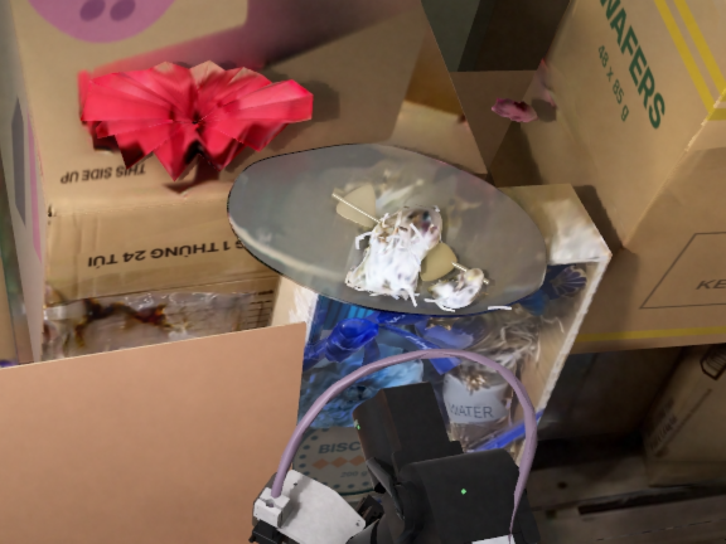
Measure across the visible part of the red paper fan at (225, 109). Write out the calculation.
Actual span ≈ 18.8 cm
Opposite edges: (97, 135), (311, 93)
Apparent span = √((311 - 97)² + (135 - 93)²) = 218 px
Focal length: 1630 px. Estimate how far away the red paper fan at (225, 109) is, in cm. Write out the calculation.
Depth = focal length · actual span / apparent span = 1630 · 18.8 / 218 = 140.6 cm
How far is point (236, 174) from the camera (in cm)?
140.5
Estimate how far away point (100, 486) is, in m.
1.266
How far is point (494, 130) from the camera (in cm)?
178.1
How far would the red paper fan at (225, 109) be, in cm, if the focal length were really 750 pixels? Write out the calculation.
Depth = focal length · actual span / apparent span = 750 · 18.8 / 218 = 64.7 cm
